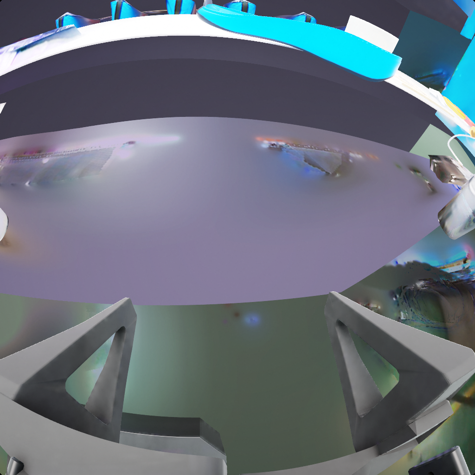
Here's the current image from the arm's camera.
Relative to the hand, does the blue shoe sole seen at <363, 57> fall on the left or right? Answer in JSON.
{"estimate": "right"}
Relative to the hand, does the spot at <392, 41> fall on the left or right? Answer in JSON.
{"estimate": "right"}
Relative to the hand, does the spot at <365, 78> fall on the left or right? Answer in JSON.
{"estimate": "right"}
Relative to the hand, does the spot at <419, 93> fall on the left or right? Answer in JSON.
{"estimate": "right"}
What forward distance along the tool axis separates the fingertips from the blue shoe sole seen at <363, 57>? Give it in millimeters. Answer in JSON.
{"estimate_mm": 116}
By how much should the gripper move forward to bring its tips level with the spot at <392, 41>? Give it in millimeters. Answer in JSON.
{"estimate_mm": 240}
